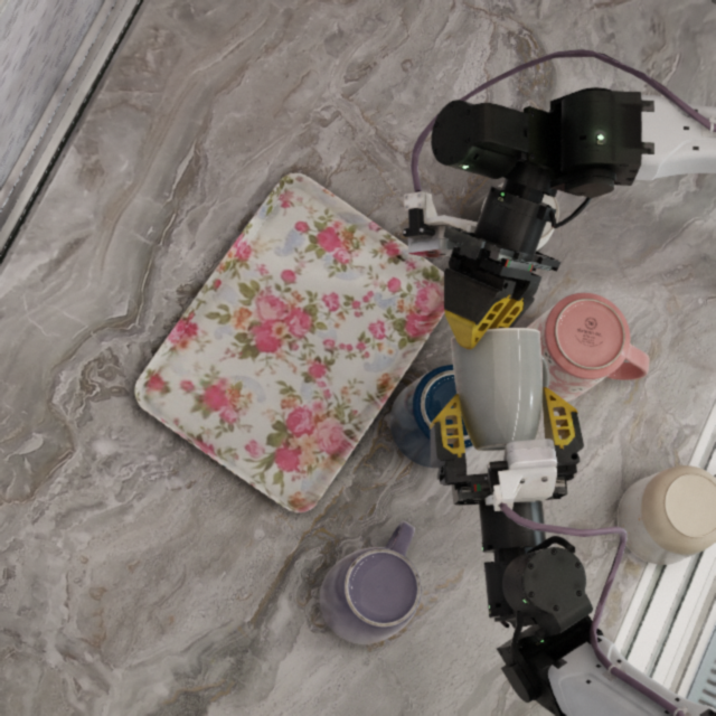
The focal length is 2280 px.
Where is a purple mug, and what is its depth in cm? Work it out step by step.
Position in the image: (377, 583)
Edge pixels: (355, 551), (402, 628)
Size in the image = sqrt((402 - 355)**2 + (628 - 551)**2) = 90 px
Physical size ~ 8.4 cm
Distance = focal length * physical size / size in the image = 2280 * 8.4 / 90 = 212.8 cm
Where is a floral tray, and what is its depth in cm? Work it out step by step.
Position in the image: (244, 384)
Edge pixels: (214, 459), (378, 226)
Size in the image = sqrt((378 - 214)**2 + (459 - 226)**2) = 285 px
Physical size ~ 29.1 cm
Distance = focal length * physical size / size in the image = 2280 * 29.1 / 285 = 232.8 cm
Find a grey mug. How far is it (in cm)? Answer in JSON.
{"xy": [493, 397], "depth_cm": 201.9}
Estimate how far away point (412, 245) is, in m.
2.064
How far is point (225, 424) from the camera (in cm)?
221.4
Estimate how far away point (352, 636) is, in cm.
215.9
